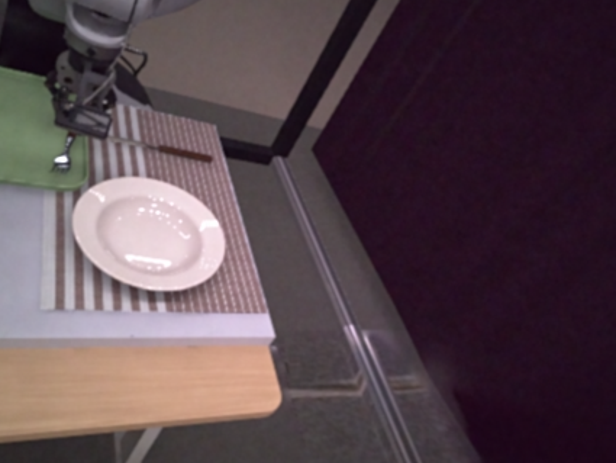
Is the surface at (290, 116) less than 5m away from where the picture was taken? Yes.
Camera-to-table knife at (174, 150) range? About 0.972m.
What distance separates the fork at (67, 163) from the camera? About 0.835m.
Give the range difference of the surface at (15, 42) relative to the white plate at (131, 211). About 0.356m.
